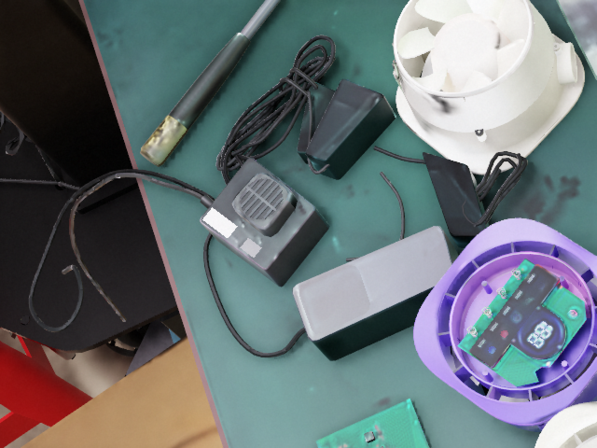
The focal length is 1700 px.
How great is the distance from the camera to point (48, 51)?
1.83 m

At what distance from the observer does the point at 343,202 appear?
1437 millimetres

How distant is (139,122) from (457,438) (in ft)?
1.41

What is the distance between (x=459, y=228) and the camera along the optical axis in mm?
1365

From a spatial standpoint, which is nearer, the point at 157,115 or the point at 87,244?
the point at 157,115

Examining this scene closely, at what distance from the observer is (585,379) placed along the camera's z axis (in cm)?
120.4

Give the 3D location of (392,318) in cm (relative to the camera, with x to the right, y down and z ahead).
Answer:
(7.4, 7.5, 134.9)

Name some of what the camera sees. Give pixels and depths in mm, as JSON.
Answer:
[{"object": "black cord coil", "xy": [232, 144], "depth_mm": 1477}, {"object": "black power box", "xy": [276, 246], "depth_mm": 1395}, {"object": "circuit board", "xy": [520, 307], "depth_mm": 1240}, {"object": "black wedge adapter", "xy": [359, 118], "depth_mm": 1419}]

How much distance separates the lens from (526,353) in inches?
48.21

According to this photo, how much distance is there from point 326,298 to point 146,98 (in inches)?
12.04

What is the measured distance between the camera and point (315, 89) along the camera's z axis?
146.4 cm

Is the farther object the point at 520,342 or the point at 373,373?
the point at 373,373

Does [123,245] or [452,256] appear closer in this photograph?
[452,256]

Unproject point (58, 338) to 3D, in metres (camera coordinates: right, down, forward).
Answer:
(-0.287, 0.137, 2.034)

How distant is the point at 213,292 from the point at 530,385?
0.32 metres

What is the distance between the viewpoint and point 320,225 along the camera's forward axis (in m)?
1.42

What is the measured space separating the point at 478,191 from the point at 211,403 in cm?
28.0

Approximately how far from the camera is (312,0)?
1529 millimetres
